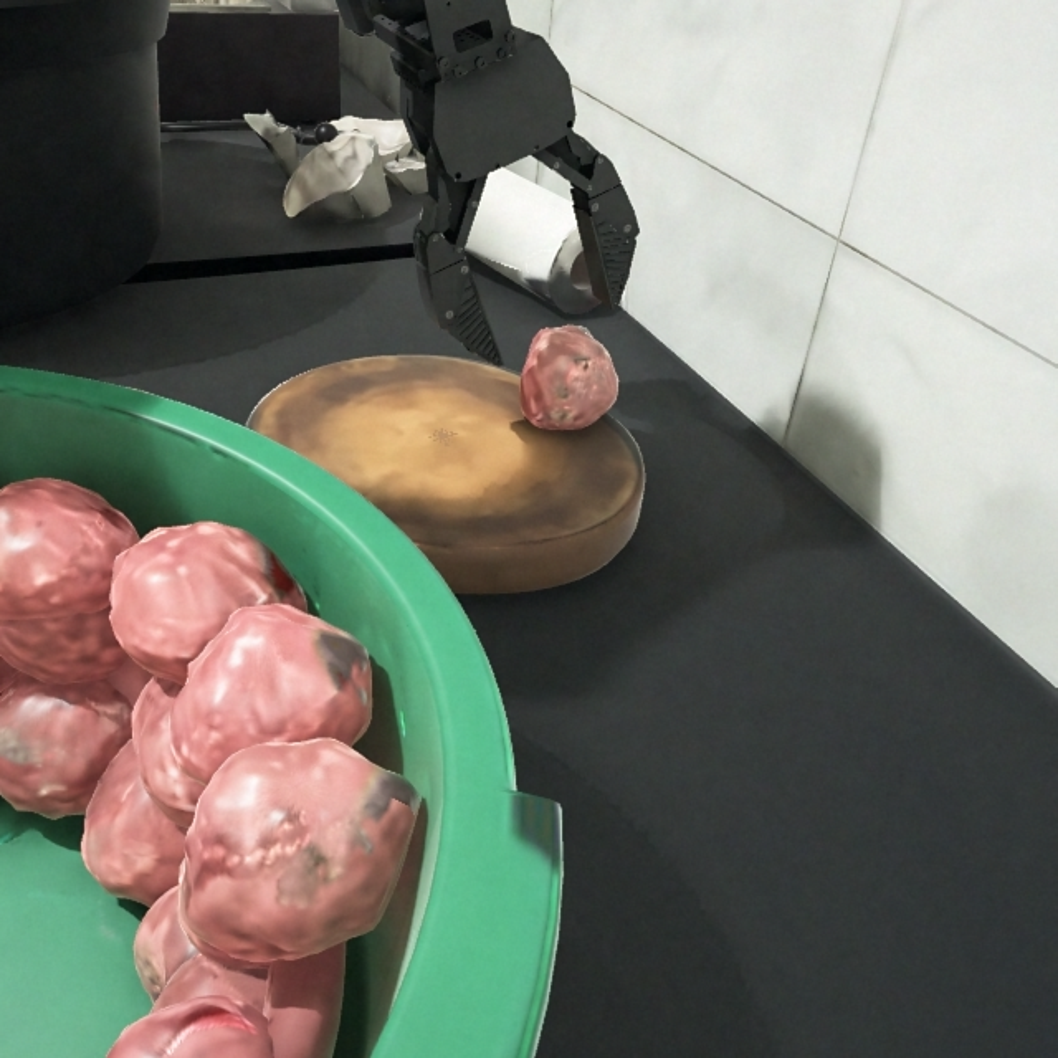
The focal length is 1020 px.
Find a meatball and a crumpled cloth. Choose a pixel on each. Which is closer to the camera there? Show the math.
Meatball: at (313, 875), depth ~ 27.7 cm
Crumpled cloth: at (341, 194), depth ~ 103.0 cm
Compare the depths: 27.7 < 103.0
Closer to the camera: meatball
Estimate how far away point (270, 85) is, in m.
1.286
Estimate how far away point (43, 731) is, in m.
0.405
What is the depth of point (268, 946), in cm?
28.3
